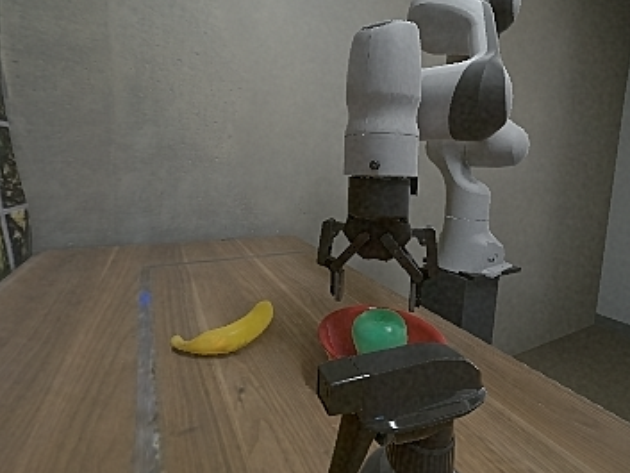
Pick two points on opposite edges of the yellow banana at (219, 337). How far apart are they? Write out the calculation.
Physical span ≈ 13.5 cm
Opposite edges: (184, 351), (272, 316)
Span in pixels = √((272 - 184)² + (351 - 316)²) = 95 px
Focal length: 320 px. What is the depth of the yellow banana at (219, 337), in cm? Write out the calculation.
Distance from the camera = focal length × physical span / span in pixels = 320 × 13.5 / 95 = 45.5 cm
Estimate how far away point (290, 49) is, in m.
1.104
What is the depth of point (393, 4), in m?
1.283
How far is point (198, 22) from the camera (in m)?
0.963
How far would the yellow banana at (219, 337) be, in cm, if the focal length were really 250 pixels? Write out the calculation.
Distance from the camera = focal length × physical span / span in pixels = 250 × 13.5 / 95 = 35.5 cm
